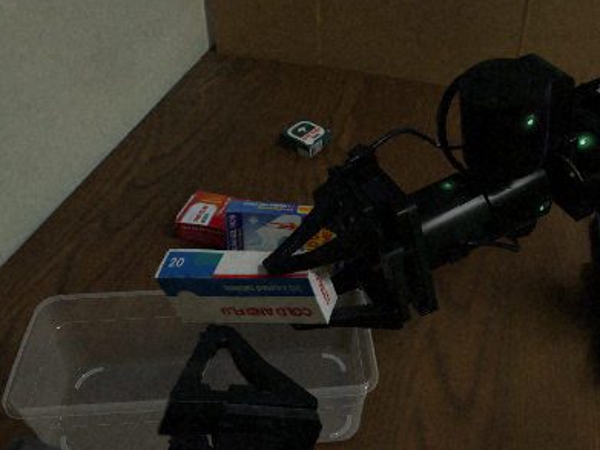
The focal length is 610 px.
Given the white box at (240,284) and the small dark green box at (312,138), return the one closer to the camera. Answer in JSON. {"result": "white box"}
the depth at point (123,194)? Give it in cm. Answer in JSON. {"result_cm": 90.2}
What distance separates point (574,435) from the camera? Give it in cm. Answer in JSON. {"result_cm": 59.7}
What's the depth of point (135,134) in this frame? Give it in cm. Answer in JSON. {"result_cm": 102.3}
How far away from the viewer does point (359,33) sit? Give it in cm. Answer in JSON. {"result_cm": 115.7}
